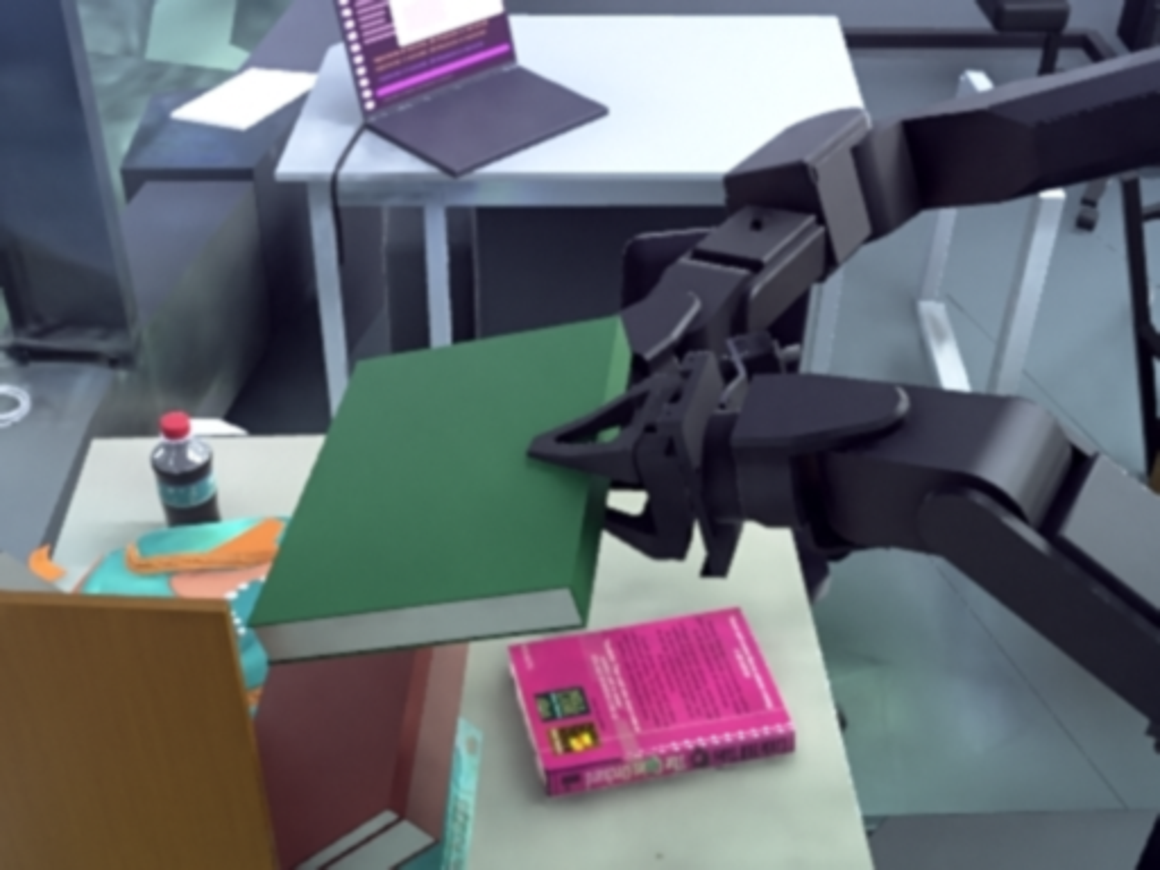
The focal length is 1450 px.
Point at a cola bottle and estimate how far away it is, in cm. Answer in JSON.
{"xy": [191, 506], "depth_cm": 150.6}
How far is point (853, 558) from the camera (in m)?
2.669
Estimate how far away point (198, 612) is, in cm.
64.5
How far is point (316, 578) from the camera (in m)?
0.731
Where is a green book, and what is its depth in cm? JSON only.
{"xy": [402, 524], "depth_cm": 74.8}
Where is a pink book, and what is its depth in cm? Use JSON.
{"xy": [676, 714], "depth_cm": 134.6}
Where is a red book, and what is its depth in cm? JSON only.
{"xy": [429, 771], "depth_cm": 80.3}
